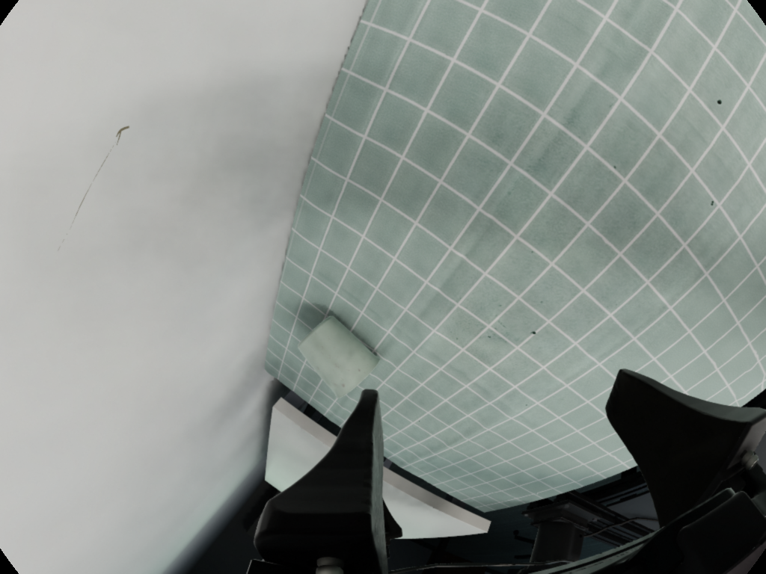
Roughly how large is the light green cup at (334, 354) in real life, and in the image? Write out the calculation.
Physical size: about 8.3 cm
Opposite edges: (311, 331), (361, 381)
Size in the image = sqrt((361 - 311)^2 + (381 - 331)^2) = 71 px
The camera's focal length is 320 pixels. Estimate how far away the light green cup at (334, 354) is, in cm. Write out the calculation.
Distance = focal length * physical size / size in the image = 320 * 8.3 / 71 = 37.4 cm
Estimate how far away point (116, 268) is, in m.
0.157
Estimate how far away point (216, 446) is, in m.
0.616
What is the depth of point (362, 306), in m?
0.376
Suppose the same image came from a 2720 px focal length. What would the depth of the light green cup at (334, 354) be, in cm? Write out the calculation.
Distance = focal length * physical size / size in the image = 2720 * 8.3 / 71 = 318.0 cm
